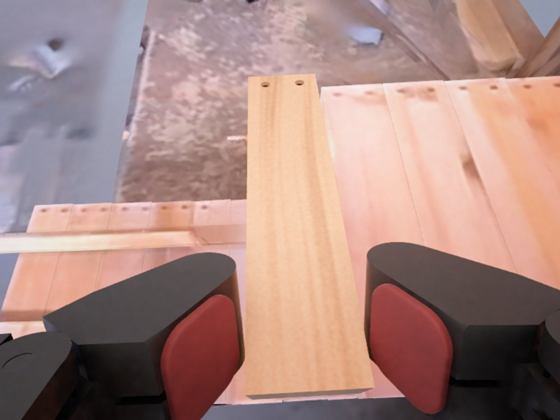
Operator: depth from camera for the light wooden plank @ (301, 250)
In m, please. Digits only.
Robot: 0.145
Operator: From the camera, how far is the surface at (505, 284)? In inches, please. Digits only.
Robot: 4.0
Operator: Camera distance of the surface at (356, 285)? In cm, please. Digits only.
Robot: 17.1
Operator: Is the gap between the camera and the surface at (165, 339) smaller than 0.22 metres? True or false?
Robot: True
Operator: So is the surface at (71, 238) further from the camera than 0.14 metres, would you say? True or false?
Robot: True
